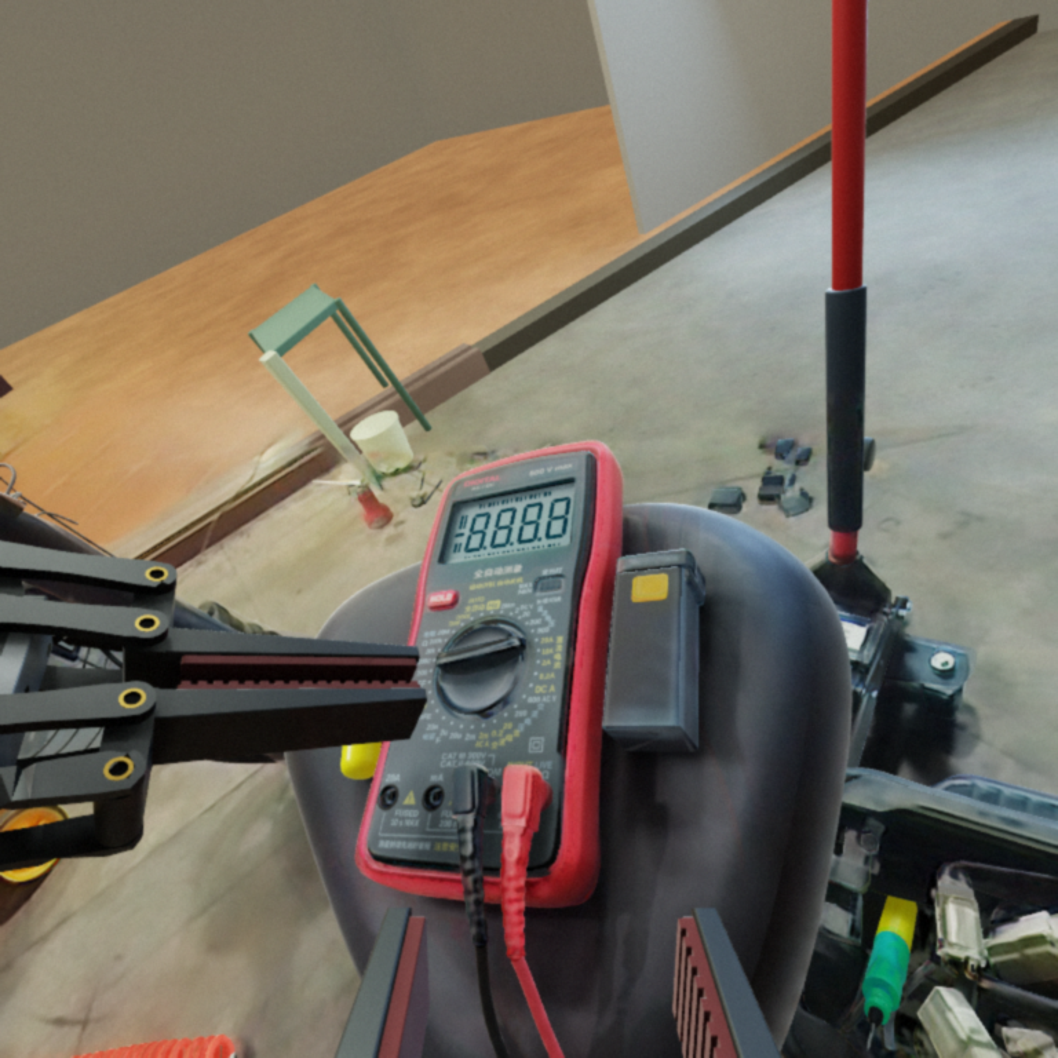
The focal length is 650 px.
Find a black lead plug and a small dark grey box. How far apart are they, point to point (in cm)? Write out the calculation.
Black lead plug: at (469, 799), depth ≈ 20.2 cm
Small dark grey box: at (664, 594), depth ≈ 23.4 cm
Difference in the image plane ≈ 9.1 cm
Depth difference = 23.4 − 20.2 = 3.2 cm
Distance = √(difference in the image plane² + depth difference²) = √(9.1² + 3.2²) = 9.6 cm
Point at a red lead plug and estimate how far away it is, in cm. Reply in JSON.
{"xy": [536, 796], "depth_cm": 19.8}
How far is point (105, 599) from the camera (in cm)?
66.8
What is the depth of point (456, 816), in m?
0.203
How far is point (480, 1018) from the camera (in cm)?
20.6
